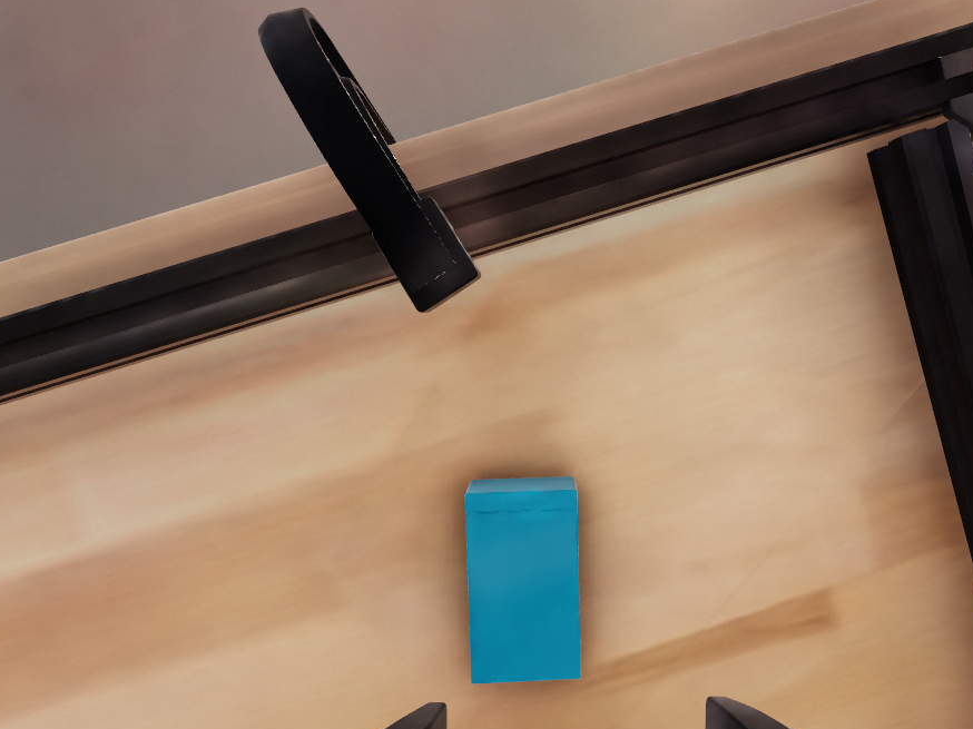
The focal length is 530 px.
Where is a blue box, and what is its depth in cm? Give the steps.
Pixel: (539, 603)
Edges: (520, 478), (527, 680)
Span in the image = √((527 − 520)² + (680 − 478)²) = 202 px
Real span ≈ 6.0 cm
Distance from the camera = focal length × real span / span in the image = 530 × 6.0 / 202 = 15.7 cm
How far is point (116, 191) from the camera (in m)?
0.991
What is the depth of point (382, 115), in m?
1.003
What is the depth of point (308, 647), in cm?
17.2
